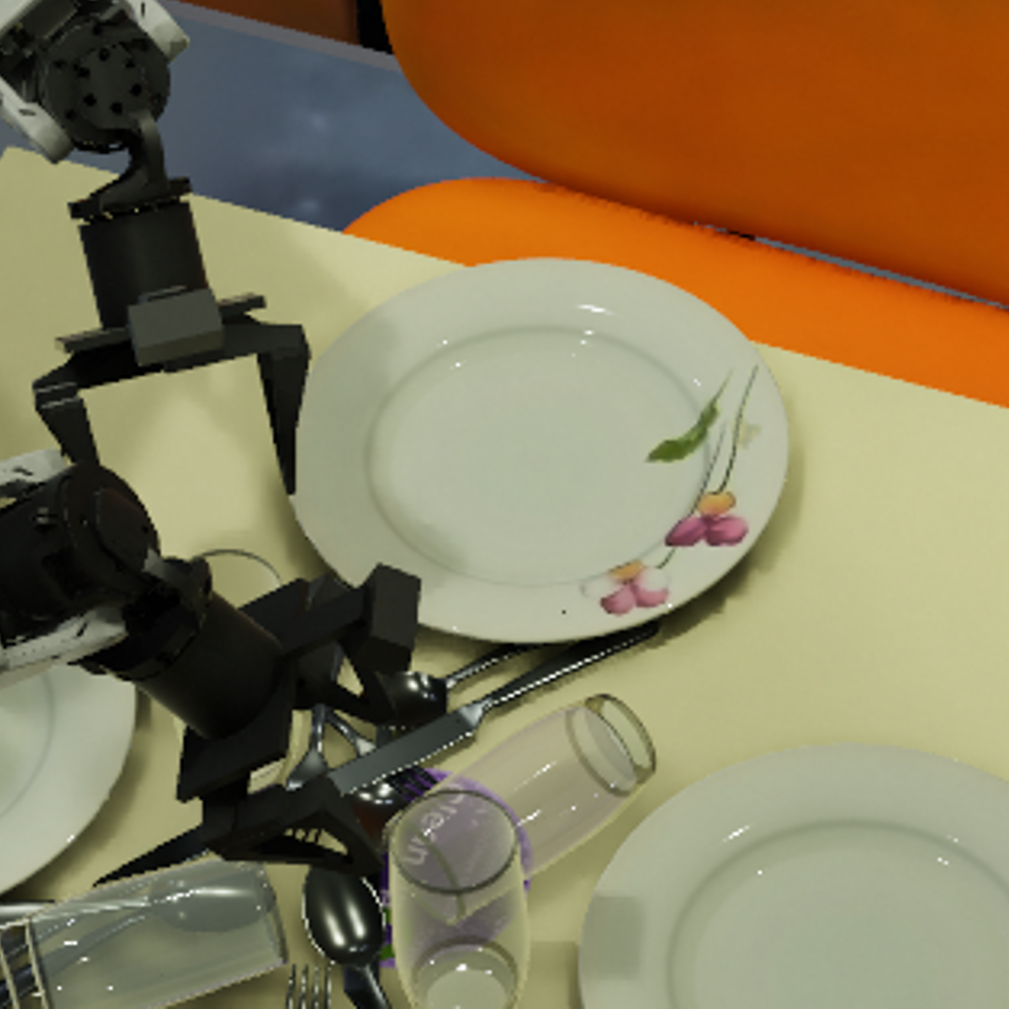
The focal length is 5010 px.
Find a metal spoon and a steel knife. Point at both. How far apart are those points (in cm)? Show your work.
Metal spoon: at (332, 907), depth ≈ 252.9 cm
Steel knife: at (576, 657), depth ≈ 263.1 cm
Offset in the image plane ≈ 17.7 cm
Depth offset = 263.1 - 252.9 = 10.2 cm
Straight-line distance = sqrt(offset in the image plane^2 + depth offset^2) = sqrt(17.7^2 + 10.2^2) = 20.4 cm
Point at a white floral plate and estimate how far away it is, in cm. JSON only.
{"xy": [608, 387], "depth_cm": 274.8}
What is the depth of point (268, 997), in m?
2.51
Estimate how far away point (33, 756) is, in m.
2.60
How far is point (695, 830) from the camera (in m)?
2.53
